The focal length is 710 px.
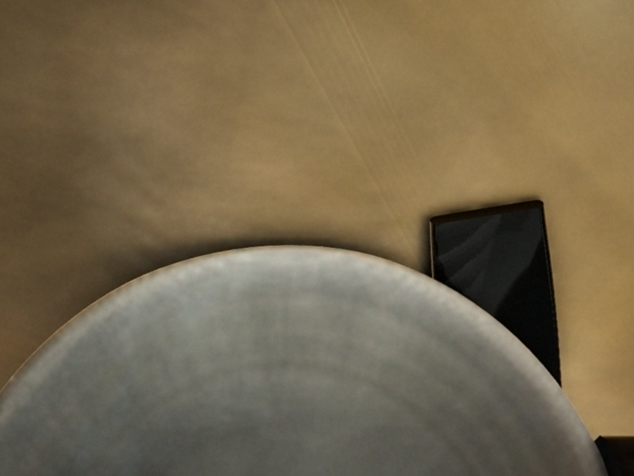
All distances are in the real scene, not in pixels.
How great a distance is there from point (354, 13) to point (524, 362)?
0.168ft

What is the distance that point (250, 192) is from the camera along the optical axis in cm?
9.9

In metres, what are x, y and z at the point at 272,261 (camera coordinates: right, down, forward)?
(-0.006, 0.003, 0.102)

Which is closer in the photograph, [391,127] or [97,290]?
[391,127]

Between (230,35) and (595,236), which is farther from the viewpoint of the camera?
(595,236)

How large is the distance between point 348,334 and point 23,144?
0.180 ft

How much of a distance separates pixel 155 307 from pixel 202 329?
0.43 inches

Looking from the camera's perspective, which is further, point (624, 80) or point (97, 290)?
point (97, 290)

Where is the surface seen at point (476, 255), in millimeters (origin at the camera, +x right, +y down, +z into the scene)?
(24, 3, 106)

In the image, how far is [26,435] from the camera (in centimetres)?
8.9

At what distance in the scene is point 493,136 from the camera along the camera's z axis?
0.09m

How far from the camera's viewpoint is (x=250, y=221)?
0.10 m

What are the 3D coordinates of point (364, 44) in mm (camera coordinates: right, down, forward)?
(6, -22, 82)

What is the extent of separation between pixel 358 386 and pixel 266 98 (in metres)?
0.06

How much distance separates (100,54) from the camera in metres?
0.08

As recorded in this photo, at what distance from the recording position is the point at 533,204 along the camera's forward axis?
3.93 inches

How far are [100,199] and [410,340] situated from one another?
50mm

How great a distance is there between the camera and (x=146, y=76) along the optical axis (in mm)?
85

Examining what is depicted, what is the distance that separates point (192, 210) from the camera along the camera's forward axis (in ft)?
0.33

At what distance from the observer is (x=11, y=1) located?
0.08 metres
